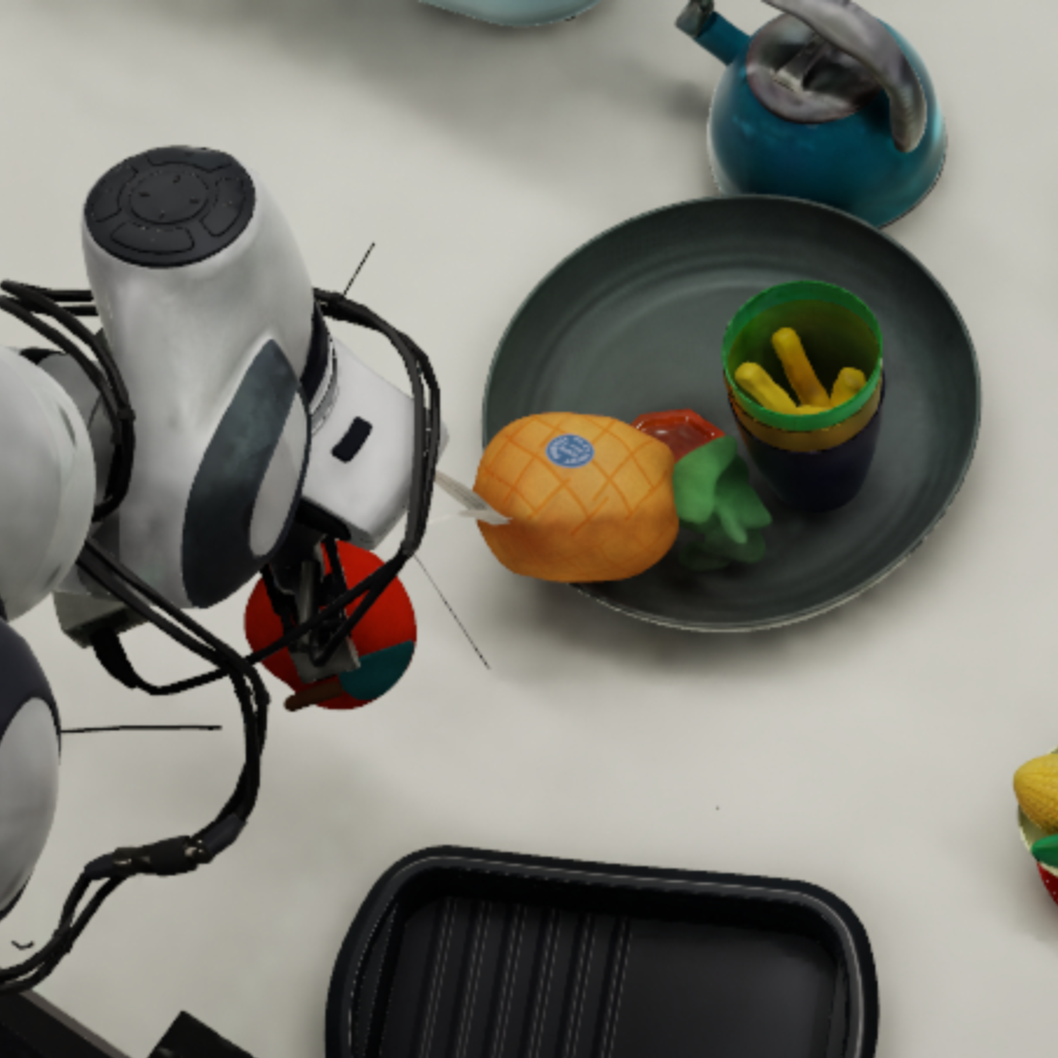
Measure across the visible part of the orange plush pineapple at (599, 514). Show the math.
Physical size ≈ 7.9 cm
Opposite edges: (590, 580), (613, 419)
Size in the image = √((613 - 590)² + (580 - 419)²) = 163 px
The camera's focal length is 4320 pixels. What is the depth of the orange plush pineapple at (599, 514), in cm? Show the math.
Depth = focal length × physical size / size in the image = 4320 × 7.9 / 163 = 209.4 cm
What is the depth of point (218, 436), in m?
1.70
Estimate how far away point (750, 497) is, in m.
2.11
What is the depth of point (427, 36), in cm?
233.2
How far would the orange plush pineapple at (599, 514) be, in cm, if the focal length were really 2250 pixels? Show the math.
Depth = focal length × physical size / size in the image = 2250 × 7.9 / 163 = 109.0 cm
